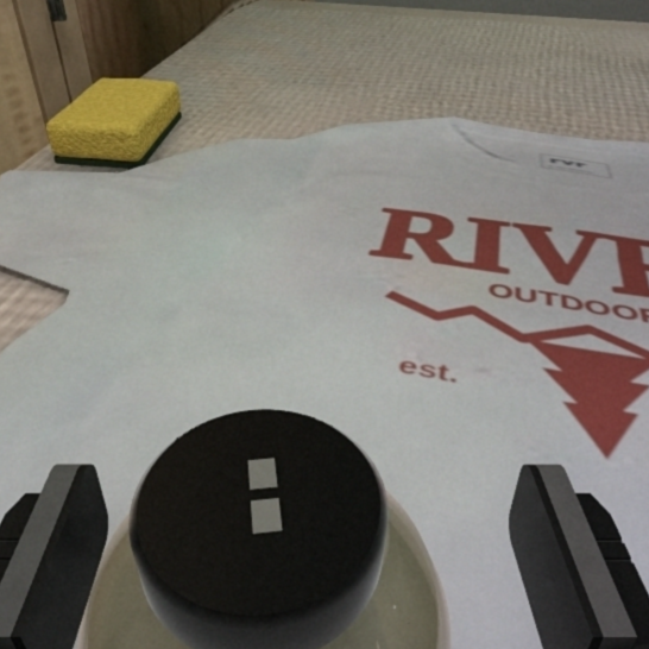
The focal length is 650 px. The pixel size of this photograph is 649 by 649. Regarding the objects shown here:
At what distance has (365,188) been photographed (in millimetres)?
417

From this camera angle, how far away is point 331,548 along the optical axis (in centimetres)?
13.0

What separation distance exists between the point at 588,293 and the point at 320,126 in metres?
0.267

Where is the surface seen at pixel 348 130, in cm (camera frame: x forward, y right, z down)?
(48.8, 1.8, -14.7)

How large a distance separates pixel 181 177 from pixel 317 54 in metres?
0.305

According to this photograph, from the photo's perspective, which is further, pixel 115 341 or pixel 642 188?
pixel 642 188

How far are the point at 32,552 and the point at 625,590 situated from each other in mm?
99

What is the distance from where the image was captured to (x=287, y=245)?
36.4 cm

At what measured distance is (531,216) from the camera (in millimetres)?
387

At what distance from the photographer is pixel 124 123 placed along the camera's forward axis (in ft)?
1.422

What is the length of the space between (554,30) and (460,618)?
0.717 metres

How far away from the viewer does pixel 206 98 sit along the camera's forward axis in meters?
0.561

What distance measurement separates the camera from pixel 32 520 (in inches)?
4.45

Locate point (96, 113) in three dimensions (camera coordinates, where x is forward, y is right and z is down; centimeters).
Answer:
(44.8, -15.9, -14.7)

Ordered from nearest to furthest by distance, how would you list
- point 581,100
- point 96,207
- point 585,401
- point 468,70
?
point 585,401 → point 96,207 → point 581,100 → point 468,70

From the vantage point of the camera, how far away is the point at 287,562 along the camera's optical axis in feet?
0.418

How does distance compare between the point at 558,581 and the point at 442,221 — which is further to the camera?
the point at 442,221

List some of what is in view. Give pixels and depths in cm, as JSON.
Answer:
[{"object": "yellow sponge", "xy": [104, 137], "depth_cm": 43.4}]
